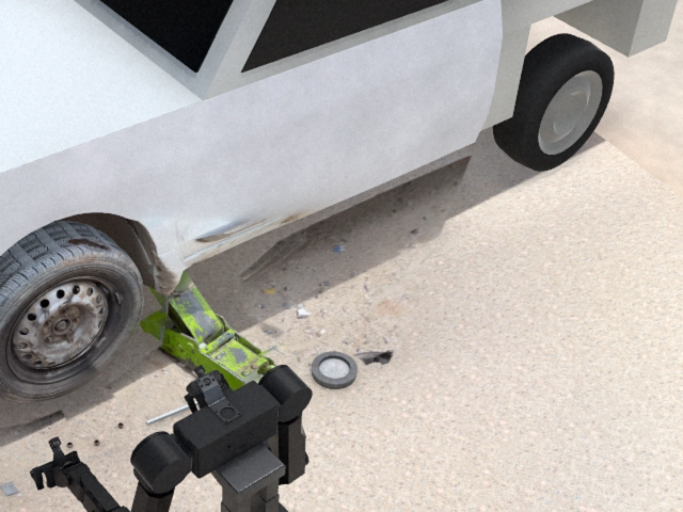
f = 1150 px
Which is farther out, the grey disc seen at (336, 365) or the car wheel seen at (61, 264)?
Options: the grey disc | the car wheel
the grey disc
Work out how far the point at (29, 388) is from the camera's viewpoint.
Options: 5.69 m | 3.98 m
3.98 m
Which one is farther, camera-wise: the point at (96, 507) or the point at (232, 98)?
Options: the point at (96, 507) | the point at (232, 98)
the point at (232, 98)
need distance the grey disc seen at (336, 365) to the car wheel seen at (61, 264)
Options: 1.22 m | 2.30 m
1.22 m
